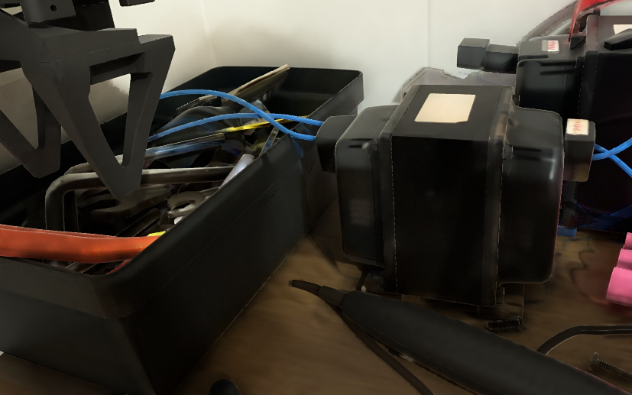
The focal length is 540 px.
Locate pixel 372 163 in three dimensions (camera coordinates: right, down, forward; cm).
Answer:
(3.4, -2.1, 32.5)

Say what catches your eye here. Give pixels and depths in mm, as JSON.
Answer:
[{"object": "black toolbox", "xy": [131, 354], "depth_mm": 280}, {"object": "black transformer", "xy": [412, 199], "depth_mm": 314}]

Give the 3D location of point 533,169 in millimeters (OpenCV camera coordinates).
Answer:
(119, -15, 292)

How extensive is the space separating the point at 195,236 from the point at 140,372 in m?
0.078

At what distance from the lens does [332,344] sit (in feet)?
1.089

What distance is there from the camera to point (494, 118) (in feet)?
1.006

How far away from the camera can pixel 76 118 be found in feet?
0.757

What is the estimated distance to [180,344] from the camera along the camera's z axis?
30.9 cm

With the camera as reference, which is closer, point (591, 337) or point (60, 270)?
point (60, 270)

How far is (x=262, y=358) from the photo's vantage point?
1.076ft

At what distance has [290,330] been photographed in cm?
34.7

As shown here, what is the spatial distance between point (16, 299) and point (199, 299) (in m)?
0.099

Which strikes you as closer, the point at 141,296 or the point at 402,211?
the point at 141,296

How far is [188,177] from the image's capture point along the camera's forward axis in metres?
0.415

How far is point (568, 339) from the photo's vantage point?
31.3cm

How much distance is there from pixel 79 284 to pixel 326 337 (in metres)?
0.153

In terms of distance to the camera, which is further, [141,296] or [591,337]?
[591,337]

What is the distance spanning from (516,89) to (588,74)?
50 mm
